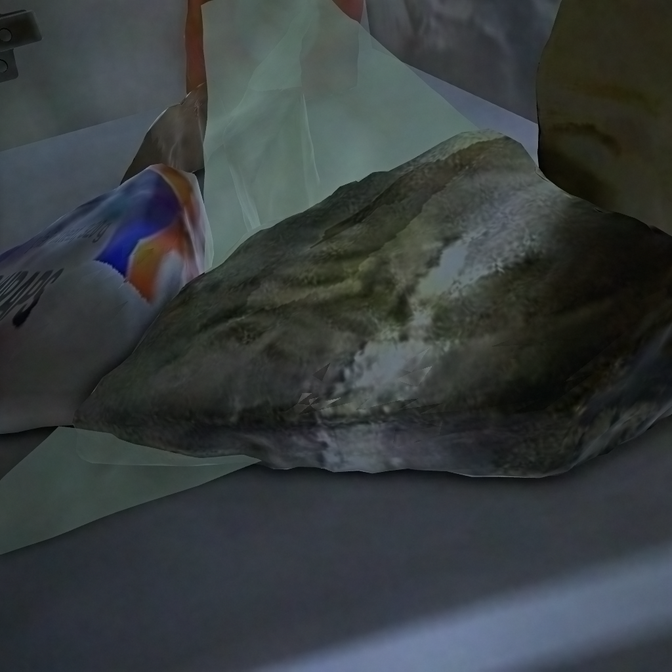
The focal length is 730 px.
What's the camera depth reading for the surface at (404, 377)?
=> 163 mm
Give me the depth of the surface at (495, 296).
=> 163 mm
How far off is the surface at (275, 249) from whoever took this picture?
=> 198 mm
